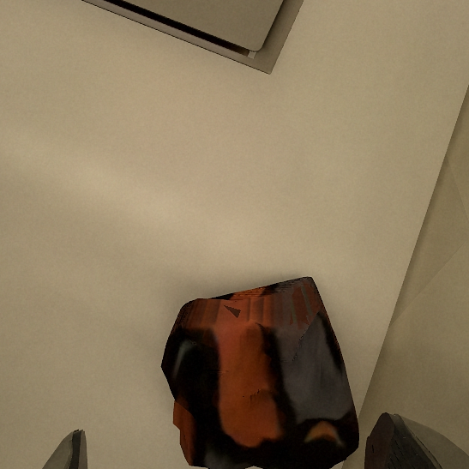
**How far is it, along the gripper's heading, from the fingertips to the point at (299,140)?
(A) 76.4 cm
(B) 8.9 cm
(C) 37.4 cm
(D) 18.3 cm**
D

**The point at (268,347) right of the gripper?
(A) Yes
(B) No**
A

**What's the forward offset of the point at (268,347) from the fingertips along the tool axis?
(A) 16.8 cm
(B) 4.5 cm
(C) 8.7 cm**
B

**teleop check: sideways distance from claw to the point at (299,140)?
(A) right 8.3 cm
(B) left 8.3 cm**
A

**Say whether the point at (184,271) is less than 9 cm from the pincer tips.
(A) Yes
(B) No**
B

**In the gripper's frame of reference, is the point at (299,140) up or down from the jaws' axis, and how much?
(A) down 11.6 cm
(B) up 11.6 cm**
B

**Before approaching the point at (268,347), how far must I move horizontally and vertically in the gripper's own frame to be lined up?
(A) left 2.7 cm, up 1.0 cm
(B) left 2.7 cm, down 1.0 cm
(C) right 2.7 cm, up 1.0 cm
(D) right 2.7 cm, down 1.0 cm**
D

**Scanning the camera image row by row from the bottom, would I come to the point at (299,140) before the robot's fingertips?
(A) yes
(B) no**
B

